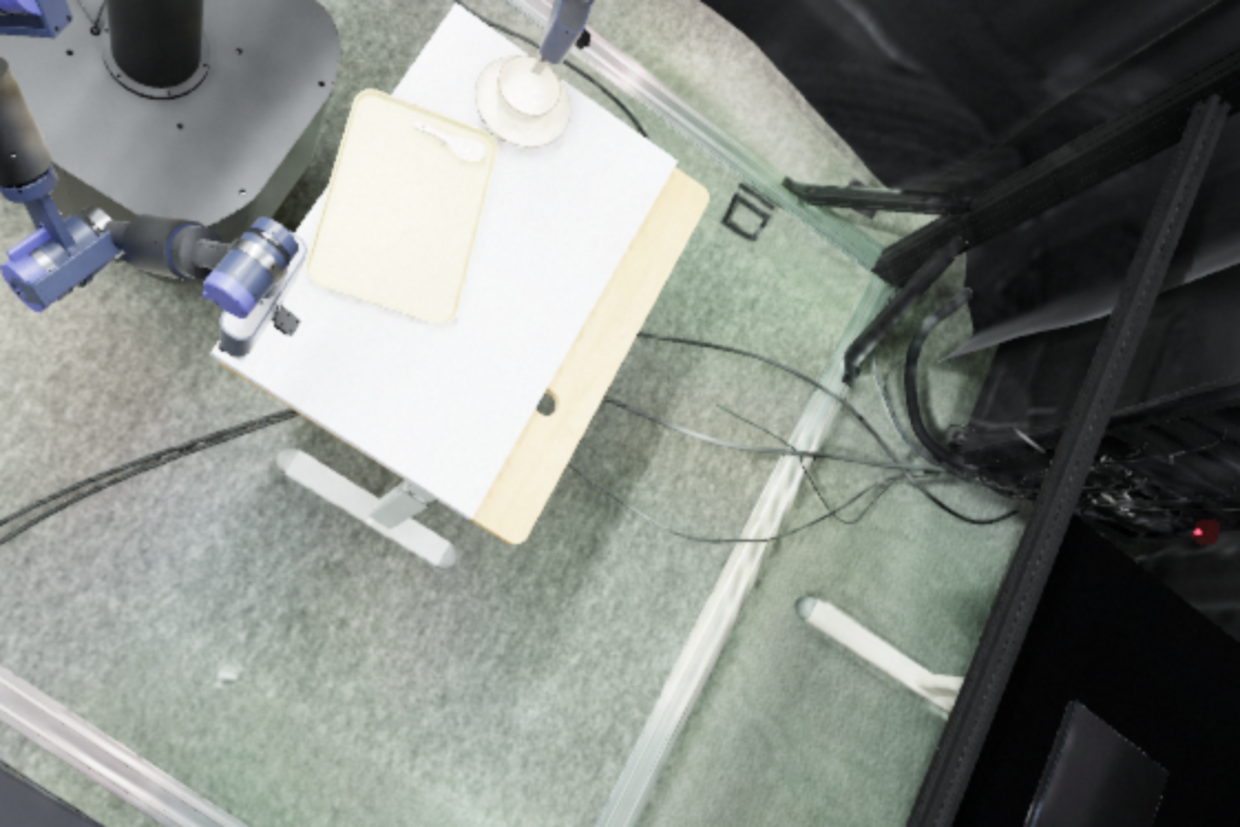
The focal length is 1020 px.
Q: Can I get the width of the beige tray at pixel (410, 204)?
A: About 0.9 feet
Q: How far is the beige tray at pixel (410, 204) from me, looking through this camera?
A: About 5.8 feet
